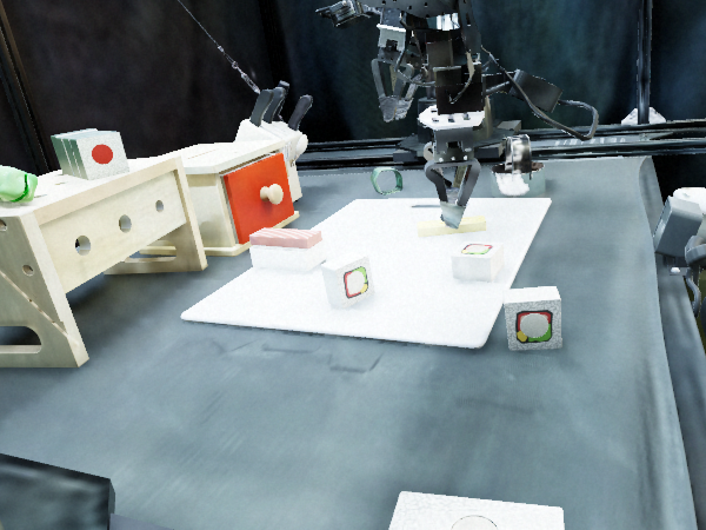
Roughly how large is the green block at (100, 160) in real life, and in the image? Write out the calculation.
Real size ≈ 3.8 cm
Edge pixels: (94, 134), (105, 177)
Size in pixels = √((105 − 94)² + (177 − 134)²) = 44 px
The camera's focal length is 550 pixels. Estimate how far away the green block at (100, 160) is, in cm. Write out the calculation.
Depth = focal length × real size ÷ size in pixels = 550 × 3.8 ÷ 44 = 47.5 cm
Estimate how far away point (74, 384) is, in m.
0.41
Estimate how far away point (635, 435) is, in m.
0.29
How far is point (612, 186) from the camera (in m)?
0.72
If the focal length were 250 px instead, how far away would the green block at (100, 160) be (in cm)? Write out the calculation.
Depth = focal length × real size ÷ size in pixels = 250 × 3.8 ÷ 44 = 21.6 cm
